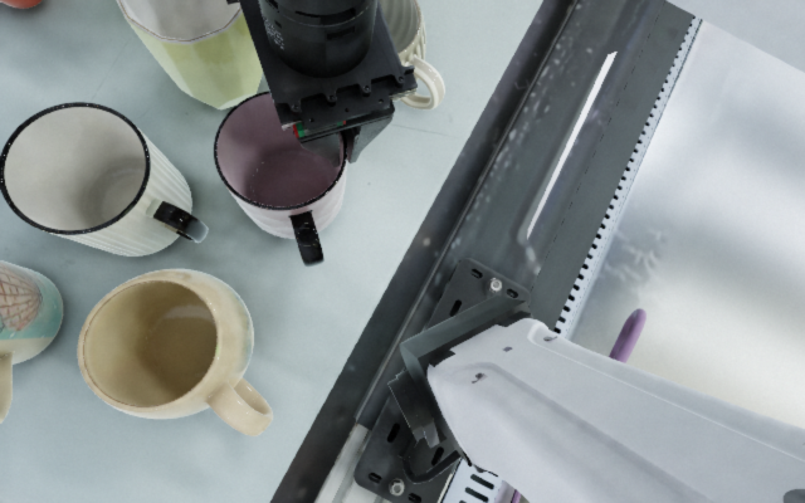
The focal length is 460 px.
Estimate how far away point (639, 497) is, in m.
0.097
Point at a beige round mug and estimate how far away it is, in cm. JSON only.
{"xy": [183, 326], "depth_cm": 36.4}
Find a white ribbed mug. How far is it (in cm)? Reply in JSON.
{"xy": [79, 167], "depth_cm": 35.1}
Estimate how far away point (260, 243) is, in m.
0.391
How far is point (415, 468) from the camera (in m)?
0.352
